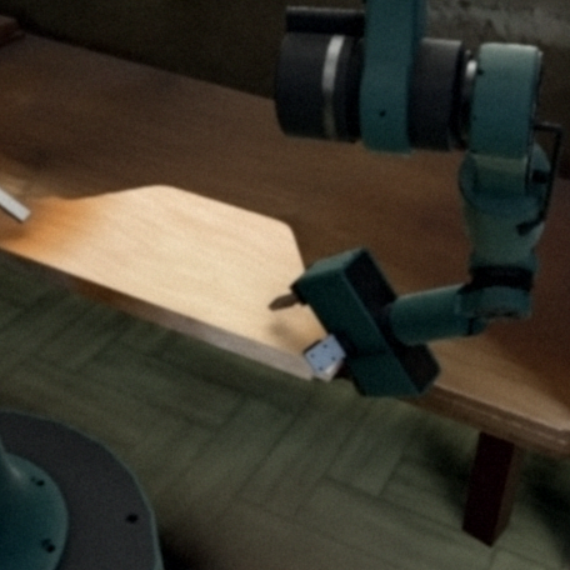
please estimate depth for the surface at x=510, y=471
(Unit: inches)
43 in
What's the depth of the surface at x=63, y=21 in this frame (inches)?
62 in
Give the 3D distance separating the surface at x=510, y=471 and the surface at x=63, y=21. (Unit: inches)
43 in
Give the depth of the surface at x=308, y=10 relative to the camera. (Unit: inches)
18 in
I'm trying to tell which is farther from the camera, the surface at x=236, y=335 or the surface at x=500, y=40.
The surface at x=500, y=40
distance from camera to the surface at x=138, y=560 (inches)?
34 in
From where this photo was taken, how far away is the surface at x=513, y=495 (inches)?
46 in
